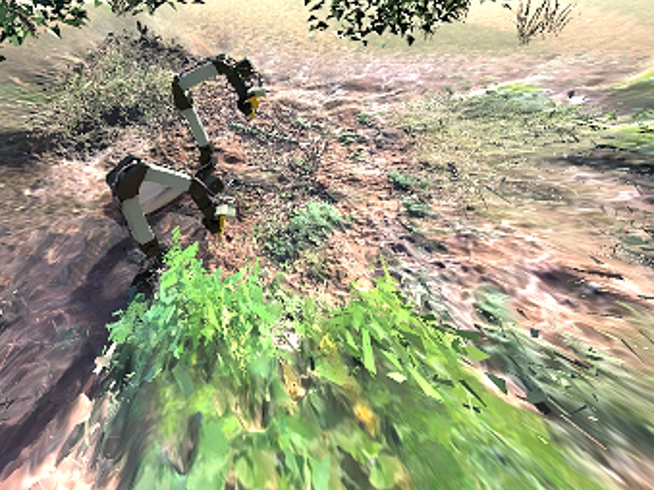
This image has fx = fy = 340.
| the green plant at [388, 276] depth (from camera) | 1.0 meters |
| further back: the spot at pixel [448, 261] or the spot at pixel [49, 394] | The spot at pixel [448, 261] |
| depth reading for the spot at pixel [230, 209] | 1.3 meters |
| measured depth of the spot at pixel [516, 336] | 1.1 meters |
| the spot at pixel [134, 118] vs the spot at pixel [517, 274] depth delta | 0.9 meters |
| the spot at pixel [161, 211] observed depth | 1.5 meters |
